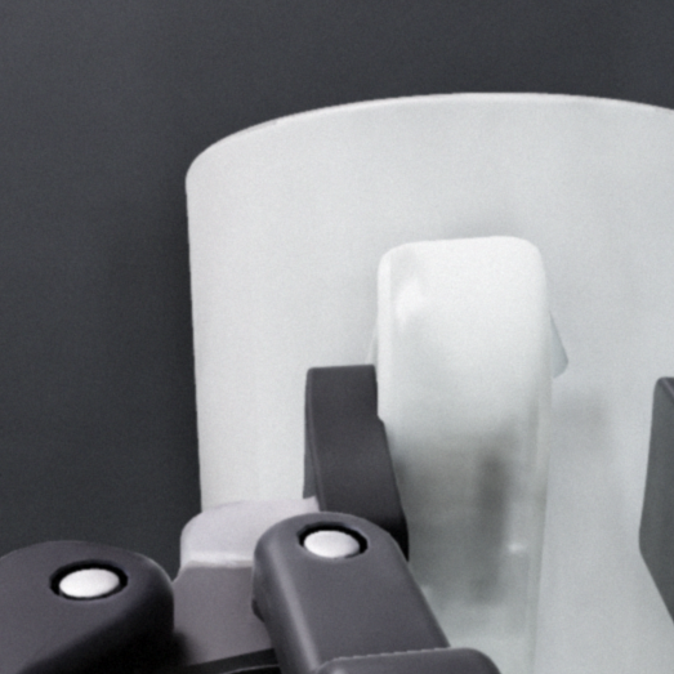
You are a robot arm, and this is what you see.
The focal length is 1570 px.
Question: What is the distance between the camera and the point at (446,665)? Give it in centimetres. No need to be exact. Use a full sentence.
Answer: Relative to the camera, the point at (446,665) sits at a depth of 10cm.

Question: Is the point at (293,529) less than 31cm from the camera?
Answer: Yes

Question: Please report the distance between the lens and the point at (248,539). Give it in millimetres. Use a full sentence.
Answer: The point at (248,539) is at a depth of 135mm.

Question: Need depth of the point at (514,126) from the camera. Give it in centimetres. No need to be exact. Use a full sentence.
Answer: The point at (514,126) appears at a camera distance of 19cm.

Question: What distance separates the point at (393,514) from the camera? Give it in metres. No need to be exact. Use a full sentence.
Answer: Measured from the camera, the point at (393,514) is 0.13m away.

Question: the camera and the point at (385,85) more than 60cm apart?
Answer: No

